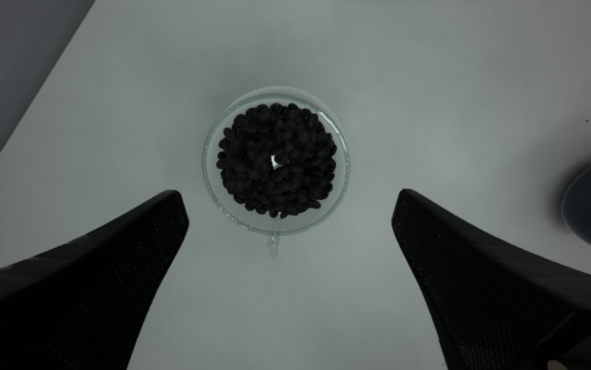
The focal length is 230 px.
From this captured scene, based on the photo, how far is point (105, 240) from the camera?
6.9 centimetres

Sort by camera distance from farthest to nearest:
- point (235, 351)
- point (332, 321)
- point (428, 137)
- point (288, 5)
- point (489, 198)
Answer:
point (235, 351) > point (332, 321) > point (489, 198) > point (428, 137) > point (288, 5)

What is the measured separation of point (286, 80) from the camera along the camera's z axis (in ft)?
0.628

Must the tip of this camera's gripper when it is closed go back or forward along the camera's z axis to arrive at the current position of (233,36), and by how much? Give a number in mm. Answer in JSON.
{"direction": "forward", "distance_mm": 69}

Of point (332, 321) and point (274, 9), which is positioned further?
point (332, 321)

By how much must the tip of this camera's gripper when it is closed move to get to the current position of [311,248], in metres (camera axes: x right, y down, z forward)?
(0.020, 0.059, 0.142)

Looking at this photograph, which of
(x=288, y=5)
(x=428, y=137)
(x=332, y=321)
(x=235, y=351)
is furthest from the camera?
(x=235, y=351)

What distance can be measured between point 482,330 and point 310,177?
0.115 m

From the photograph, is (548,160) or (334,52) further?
(548,160)

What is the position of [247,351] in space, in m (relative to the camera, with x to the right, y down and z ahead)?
(-0.065, 0.226, 0.316)

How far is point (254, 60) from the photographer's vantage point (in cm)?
18.6

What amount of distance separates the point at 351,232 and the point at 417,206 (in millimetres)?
159

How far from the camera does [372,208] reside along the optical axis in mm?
234

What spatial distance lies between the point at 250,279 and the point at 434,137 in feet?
0.788

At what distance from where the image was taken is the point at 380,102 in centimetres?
19.7

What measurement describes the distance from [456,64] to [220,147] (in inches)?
7.65

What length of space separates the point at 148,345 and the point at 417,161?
0.404 meters

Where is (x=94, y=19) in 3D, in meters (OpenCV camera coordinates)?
(-0.153, -0.125, 0.177)

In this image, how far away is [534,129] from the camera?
20.3 cm

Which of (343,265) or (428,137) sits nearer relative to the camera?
(428,137)

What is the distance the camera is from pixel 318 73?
18.9 centimetres

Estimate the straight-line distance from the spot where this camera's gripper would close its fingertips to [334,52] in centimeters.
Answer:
13.9

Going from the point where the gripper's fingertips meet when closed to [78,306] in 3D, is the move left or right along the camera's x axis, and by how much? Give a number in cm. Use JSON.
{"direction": "left", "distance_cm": 5.2}

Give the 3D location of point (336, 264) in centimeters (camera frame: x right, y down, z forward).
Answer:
(4.6, 8.8, 26.0)

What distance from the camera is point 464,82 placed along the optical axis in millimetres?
190

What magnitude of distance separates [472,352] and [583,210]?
0.796 feet

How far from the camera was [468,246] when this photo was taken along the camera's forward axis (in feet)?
0.218
